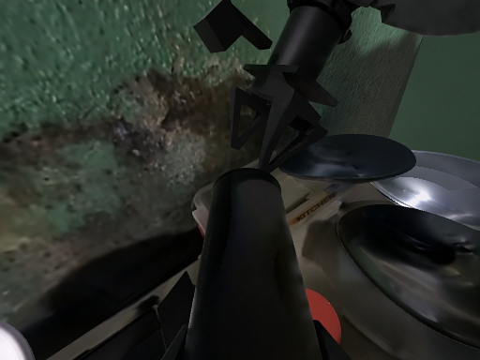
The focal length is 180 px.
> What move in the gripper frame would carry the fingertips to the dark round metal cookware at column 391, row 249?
Right: 247 mm, down: 90 mm, forward: 179 mm.
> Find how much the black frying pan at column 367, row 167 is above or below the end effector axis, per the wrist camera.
Up: 32 mm.
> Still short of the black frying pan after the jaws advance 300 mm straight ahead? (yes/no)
No.
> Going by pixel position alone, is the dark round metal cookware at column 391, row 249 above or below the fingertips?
Above.
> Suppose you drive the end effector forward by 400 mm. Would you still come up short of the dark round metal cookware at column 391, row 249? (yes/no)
No.
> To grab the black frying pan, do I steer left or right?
Right.
